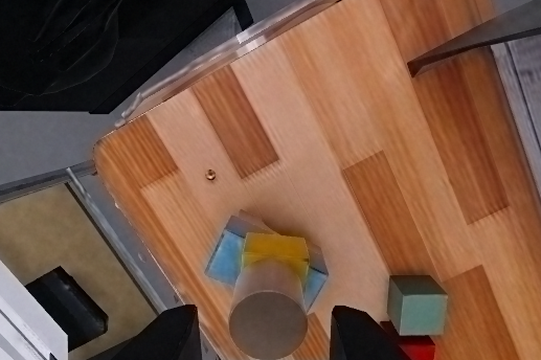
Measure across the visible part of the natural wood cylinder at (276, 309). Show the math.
Physical size ≈ 2.7 cm
Edges: (230, 309), (305, 309)
Size in pixels = 305 - 230 = 75 px
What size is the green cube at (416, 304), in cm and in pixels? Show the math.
Physical size ≈ 3.9 cm
Edges: (416, 275), (416, 334)
Size in pixels = 334 - 275 = 59 px
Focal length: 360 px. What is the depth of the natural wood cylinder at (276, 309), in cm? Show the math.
Distance from the camera = focal length · physical size / size in pixels = 360 · 2.7 / 75 = 13.0 cm
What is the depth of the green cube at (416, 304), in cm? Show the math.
Distance from the camera = focal length · physical size / size in pixels = 360 · 3.9 / 59 = 23.8 cm
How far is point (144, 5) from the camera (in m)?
0.459
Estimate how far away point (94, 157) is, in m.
0.229
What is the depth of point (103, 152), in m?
0.228
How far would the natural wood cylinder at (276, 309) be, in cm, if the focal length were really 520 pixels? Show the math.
Distance from the camera = focal length · physical size / size in pixels = 520 · 2.7 / 75 = 18.7 cm
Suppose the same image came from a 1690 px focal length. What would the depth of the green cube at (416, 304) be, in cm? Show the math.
Distance from the camera = focal length · physical size / size in pixels = 1690 · 3.9 / 59 = 111.7 cm
